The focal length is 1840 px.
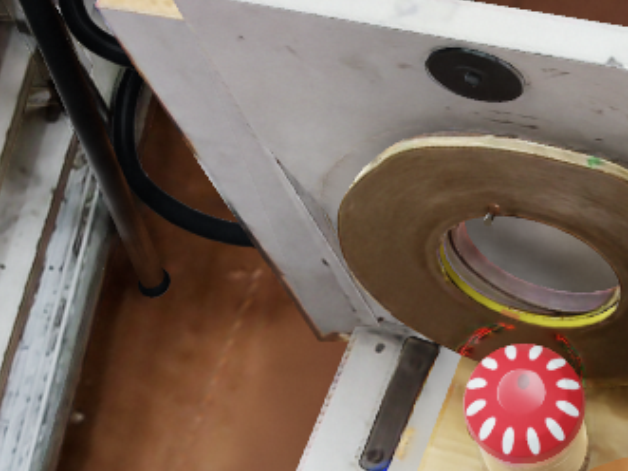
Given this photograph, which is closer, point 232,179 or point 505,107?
point 505,107

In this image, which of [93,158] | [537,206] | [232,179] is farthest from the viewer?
[93,158]

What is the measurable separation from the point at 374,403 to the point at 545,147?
10.30 inches

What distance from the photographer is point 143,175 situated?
1850mm

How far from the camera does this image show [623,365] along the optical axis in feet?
2.634

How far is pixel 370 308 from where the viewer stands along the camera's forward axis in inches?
37.57

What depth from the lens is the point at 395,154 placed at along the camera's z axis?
2.490ft

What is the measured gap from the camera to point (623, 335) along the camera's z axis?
78.6cm

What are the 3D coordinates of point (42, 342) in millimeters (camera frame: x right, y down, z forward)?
(-264, 105, 1808)

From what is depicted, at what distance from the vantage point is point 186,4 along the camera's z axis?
2.387 ft

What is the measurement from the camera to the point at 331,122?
2.589ft

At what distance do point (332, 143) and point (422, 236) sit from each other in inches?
2.31

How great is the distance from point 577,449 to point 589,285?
0.103 m

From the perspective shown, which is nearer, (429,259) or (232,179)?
(429,259)

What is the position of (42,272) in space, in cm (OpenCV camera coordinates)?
(-27.0, 3.7, 185.0)

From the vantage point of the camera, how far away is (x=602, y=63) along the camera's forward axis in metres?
0.648

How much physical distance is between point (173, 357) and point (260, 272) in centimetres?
12.4

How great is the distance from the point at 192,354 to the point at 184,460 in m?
0.115

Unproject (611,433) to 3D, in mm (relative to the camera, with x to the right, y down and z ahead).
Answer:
(135, 90, 826)

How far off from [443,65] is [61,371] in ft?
3.771

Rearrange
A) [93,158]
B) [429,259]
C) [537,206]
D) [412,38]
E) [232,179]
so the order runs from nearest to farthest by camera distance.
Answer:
1. [412,38]
2. [537,206]
3. [429,259]
4. [232,179]
5. [93,158]

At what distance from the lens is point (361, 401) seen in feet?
3.108
